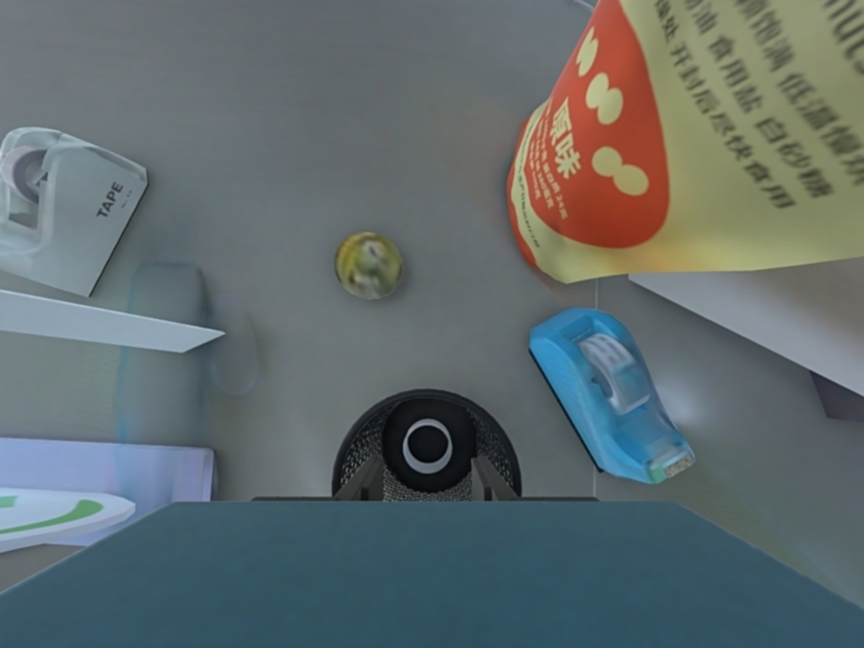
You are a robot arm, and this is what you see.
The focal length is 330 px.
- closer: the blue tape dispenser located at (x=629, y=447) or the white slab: the white slab
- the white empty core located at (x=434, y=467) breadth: 0.04 meters
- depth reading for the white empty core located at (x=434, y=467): 0.24 meters
